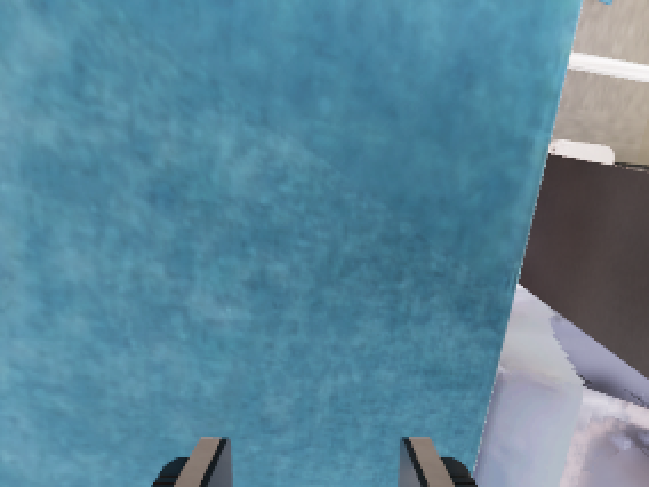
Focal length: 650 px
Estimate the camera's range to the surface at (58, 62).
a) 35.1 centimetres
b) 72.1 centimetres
a)
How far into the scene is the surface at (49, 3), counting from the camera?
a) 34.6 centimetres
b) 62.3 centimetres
a)
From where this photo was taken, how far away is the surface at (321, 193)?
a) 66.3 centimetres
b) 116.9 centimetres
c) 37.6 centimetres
c)
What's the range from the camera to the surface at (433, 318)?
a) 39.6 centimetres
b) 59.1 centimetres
a)
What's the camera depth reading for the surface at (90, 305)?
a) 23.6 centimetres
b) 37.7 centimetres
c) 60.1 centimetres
b)
